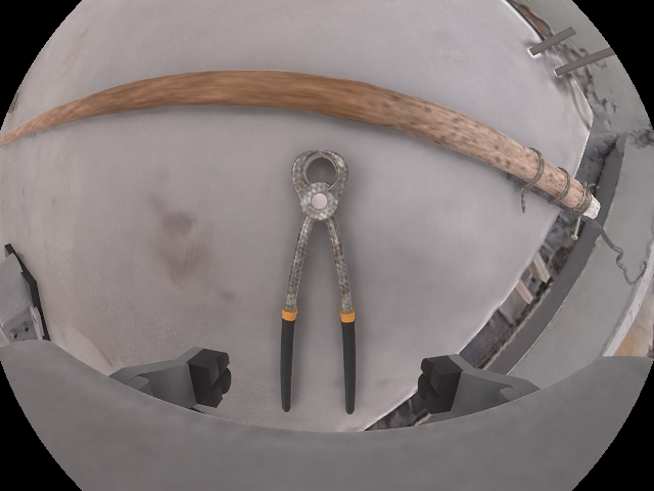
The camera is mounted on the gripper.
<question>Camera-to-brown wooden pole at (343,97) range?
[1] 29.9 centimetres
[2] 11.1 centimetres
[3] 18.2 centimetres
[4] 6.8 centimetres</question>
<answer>2</answer>
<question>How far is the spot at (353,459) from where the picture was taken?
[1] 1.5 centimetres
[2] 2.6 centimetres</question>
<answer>2</answer>
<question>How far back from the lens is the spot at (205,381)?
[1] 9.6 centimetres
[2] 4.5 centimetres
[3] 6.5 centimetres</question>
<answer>3</answer>
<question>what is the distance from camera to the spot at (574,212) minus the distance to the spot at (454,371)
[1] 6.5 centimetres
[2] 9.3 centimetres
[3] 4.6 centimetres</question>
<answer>1</answer>
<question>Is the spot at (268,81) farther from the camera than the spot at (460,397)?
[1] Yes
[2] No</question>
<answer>1</answer>
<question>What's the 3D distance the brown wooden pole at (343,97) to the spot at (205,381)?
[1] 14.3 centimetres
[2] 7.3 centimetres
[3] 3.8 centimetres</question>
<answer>1</answer>
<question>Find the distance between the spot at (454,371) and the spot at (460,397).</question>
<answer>1.1 centimetres</answer>
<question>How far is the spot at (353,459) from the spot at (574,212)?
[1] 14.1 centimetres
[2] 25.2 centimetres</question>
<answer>2</answer>
